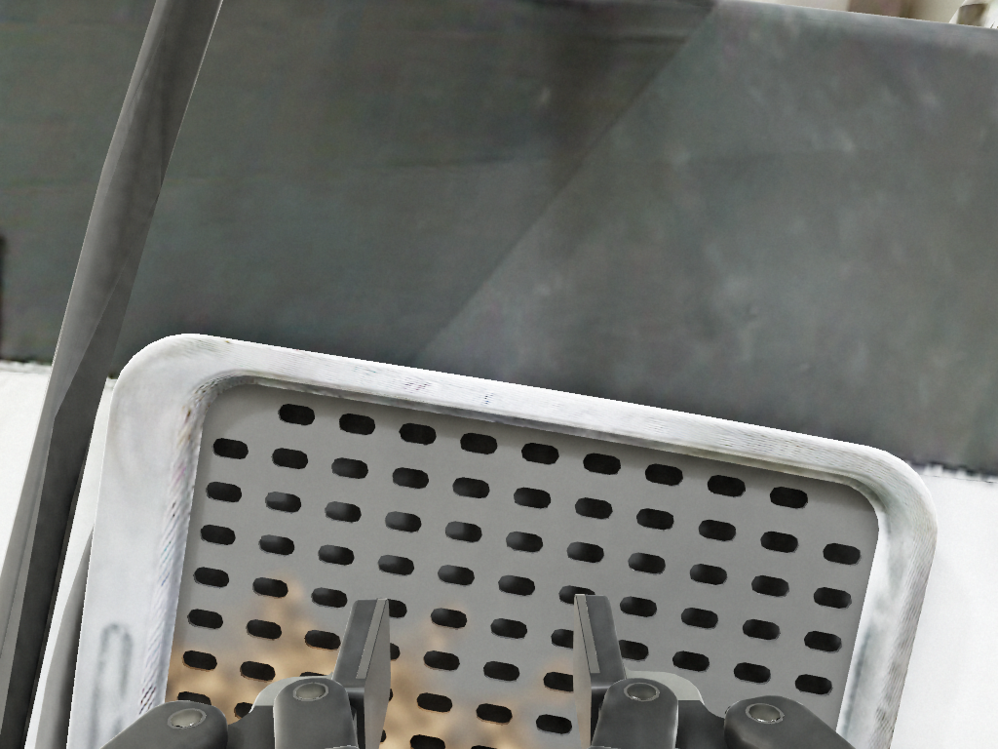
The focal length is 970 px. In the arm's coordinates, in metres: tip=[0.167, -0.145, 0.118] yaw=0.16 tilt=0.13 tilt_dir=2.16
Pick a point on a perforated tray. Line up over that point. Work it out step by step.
Perforated tray: at (139, 567)
Where the gripper would land: (502, 535)
Gap right in the picture ≈ -0.105 m
Gap up in the picture ≈ -0.009 m
Picture right, in the arm's axes = (cos(yaw), sin(yaw)) = (cos(0.16), sin(0.16)) = (0.987, 0.159)
Picture up, in the arm's axes = (-sin(yaw), cos(yaw)) = (-0.159, 0.987)
Move = gap right * picture right + gap up * picture up = -0.105 * (0.987, 0.159) + (-0.009) * (-0.159, 0.987) = (-0.102, -0.026) m
Target = tip + move = (0.167, -0.145) + (-0.102, -0.026) = (0.065, -0.171) m
Distance to move = sqrt((-0.102)^2 + (-0.026)^2) = 0.105 m
Lined up to begin with (within 0.02 m)? 0.105 >= 0.02, so no
